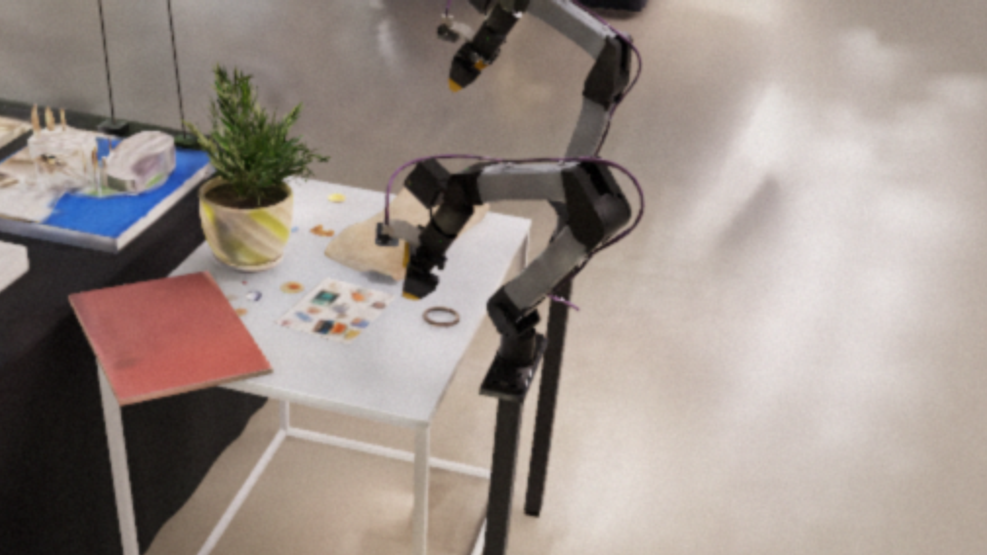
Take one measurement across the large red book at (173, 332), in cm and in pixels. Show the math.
Real span: about 25.8 cm
Endpoints: (93, 350), (240, 319)
Span in the image = sqrt((240 - 93)^2 + (350 - 319)^2) = 150 px
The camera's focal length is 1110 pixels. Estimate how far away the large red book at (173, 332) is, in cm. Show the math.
Distance from the camera = focal length * real span / span in the image = 1110 * 25.8 / 150 = 190.9 cm
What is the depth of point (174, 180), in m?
2.54
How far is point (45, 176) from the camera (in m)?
2.45
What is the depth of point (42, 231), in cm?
230.9
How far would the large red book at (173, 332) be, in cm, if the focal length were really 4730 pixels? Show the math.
Distance from the camera = focal length * real span / span in the image = 4730 * 25.8 / 150 = 813.6 cm
